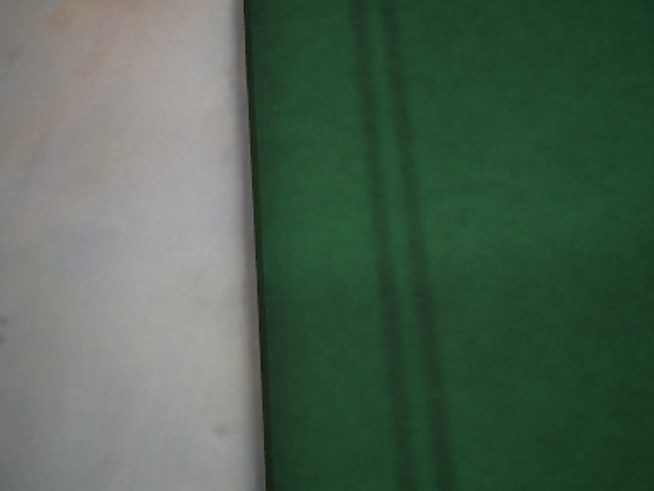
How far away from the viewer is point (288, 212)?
11.9cm

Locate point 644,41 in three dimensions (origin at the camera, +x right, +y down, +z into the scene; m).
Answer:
(0.038, -0.025, 0.122)

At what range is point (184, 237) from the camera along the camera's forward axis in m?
0.125

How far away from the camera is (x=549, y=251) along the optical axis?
0.113 meters

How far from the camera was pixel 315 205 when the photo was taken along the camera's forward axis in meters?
0.119

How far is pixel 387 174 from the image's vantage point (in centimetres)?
11.9

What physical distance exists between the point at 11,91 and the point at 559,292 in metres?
0.077

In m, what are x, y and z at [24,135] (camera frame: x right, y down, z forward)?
(-0.040, -0.014, 0.134)

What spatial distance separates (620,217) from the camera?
11.3 cm

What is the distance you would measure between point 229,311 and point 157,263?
11 mm

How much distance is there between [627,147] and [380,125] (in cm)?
2.9

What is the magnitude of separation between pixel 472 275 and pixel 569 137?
0.021 m

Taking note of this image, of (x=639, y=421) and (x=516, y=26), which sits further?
(x=516, y=26)

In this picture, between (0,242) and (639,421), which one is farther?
(0,242)

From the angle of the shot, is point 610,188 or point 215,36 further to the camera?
point 215,36

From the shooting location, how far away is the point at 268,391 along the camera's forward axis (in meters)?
0.111

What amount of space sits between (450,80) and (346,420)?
43 mm

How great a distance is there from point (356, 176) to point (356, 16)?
2.3 centimetres

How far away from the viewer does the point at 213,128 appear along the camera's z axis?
13.1cm

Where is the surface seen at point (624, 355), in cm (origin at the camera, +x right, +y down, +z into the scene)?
(3.1, 1.2, 10.7)

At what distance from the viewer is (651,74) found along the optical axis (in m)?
0.120
